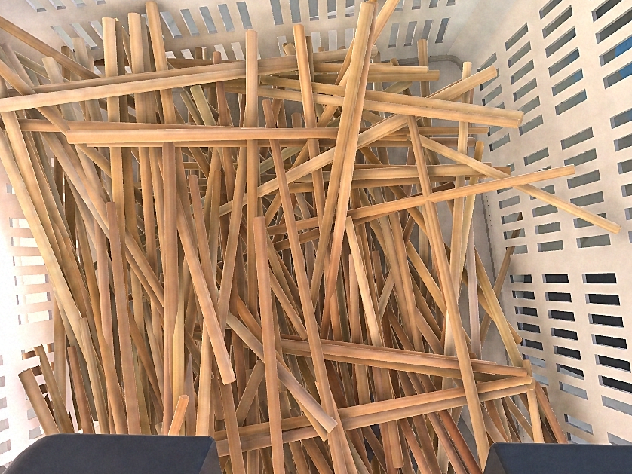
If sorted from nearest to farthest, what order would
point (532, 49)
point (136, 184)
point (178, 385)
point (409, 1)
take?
point (178, 385), point (532, 49), point (409, 1), point (136, 184)

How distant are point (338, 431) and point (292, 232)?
11.6 centimetres

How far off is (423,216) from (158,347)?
0.191 m

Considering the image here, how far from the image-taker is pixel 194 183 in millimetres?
284

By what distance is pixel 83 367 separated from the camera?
1.043ft

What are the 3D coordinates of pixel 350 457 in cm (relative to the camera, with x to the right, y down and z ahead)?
(2.0, 12.5, 27.3)

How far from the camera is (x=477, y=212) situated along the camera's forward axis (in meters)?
0.379

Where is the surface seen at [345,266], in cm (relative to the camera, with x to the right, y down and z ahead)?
(2.0, 1.9, 31.7)

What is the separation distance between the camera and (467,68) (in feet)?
0.930

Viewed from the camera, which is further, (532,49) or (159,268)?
(159,268)

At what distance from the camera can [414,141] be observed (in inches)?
11.04

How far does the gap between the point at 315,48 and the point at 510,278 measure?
0.242 metres

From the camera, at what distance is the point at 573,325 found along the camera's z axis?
0.947 ft

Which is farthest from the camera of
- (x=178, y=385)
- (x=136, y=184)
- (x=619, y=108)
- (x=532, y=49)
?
(x=136, y=184)

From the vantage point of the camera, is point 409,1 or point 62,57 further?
point 409,1

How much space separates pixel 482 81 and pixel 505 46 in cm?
7.0

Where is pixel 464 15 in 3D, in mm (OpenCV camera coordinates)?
(107, -158, 337)

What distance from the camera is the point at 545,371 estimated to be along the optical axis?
32.4cm

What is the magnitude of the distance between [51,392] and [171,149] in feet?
0.550

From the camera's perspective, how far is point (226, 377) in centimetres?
26.0

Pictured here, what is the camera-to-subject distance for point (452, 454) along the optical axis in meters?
0.280

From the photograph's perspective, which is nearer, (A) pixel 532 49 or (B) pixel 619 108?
(B) pixel 619 108

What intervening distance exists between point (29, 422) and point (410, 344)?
0.775 feet
